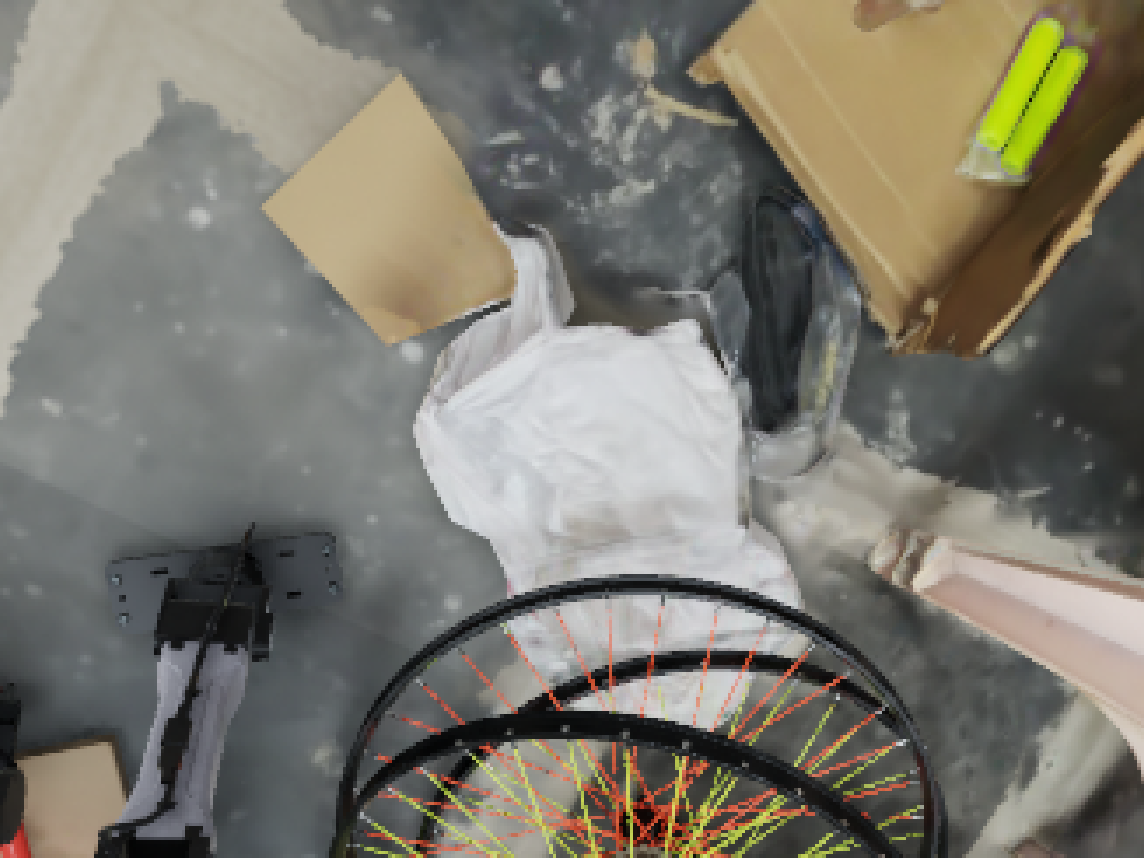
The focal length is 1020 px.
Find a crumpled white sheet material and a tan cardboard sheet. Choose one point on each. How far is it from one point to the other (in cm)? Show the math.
Crumpled white sheet material: at (603, 467), depth ≈ 94.0 cm
Tan cardboard sheet: at (358, 194), depth ≈ 92.8 cm
Gap across the image ≈ 33.3 cm
Depth gap = 94.0 - 92.8 = 1.2 cm
Distance = √(gap across the image² + depth gap²) = √(33.3² + 1.2²) = 33.3 cm
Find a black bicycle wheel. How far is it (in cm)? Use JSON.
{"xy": [753, 765], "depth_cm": 81.0}
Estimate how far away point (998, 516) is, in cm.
122.3
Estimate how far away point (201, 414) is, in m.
0.94
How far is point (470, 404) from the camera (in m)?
0.87
